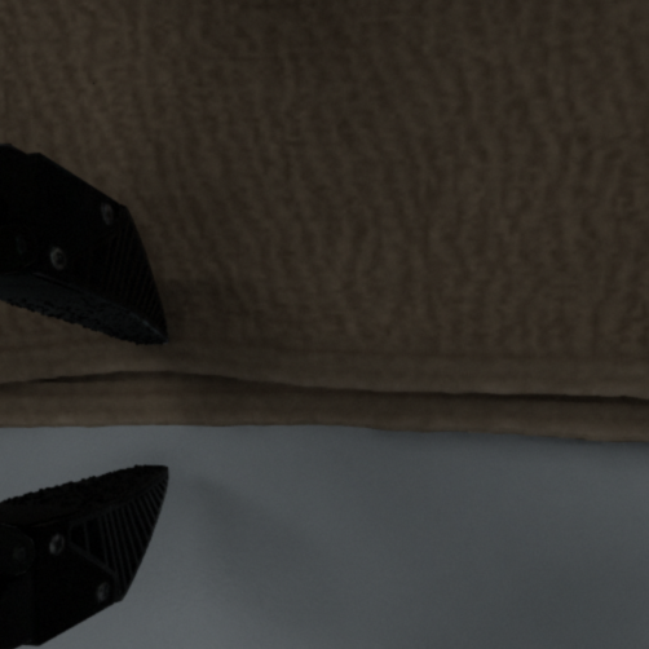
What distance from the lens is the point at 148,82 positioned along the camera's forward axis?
0.656ft

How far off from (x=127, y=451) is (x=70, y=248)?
0.100 meters

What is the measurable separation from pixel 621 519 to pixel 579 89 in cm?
13.1

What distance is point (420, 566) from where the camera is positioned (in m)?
0.198

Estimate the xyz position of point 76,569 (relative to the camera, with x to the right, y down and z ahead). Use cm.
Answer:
(-5.6, 5.7, 13.2)

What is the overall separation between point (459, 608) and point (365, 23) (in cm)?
18.7

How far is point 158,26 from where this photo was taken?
19.8 cm

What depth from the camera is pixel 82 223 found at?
145mm

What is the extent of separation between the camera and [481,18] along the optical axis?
0.180 meters

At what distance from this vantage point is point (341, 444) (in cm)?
20.1

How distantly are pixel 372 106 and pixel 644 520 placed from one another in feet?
0.510

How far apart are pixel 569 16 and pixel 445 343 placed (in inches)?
3.71

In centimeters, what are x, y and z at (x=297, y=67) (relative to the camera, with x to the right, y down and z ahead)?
(-0.7, -7.3, 19.2)

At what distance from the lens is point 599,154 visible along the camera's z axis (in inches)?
6.96

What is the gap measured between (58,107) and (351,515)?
0.161 meters

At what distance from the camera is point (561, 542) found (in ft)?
0.619

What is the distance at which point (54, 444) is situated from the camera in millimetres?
221

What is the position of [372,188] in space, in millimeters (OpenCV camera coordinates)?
(16, -39, 188)
